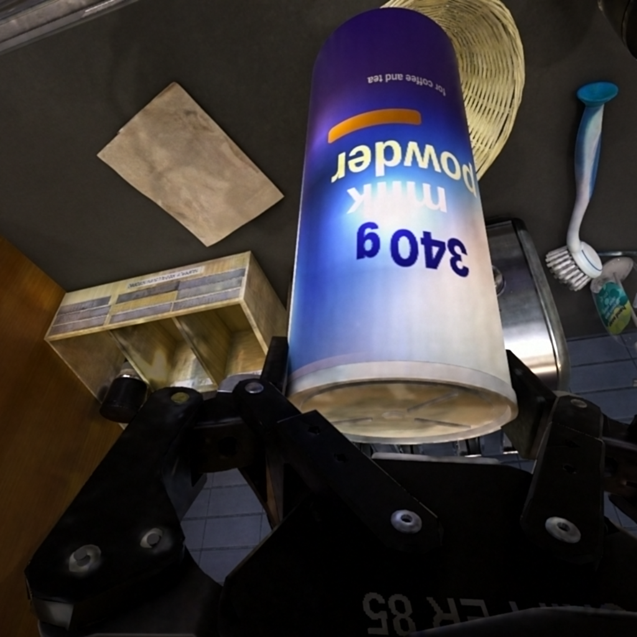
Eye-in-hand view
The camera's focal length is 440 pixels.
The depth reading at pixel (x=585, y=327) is 0.692 m.
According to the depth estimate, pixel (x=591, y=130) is 0.409 m from the camera.
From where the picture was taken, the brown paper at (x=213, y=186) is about 0.484 m away.
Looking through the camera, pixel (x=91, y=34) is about 0.375 m away.
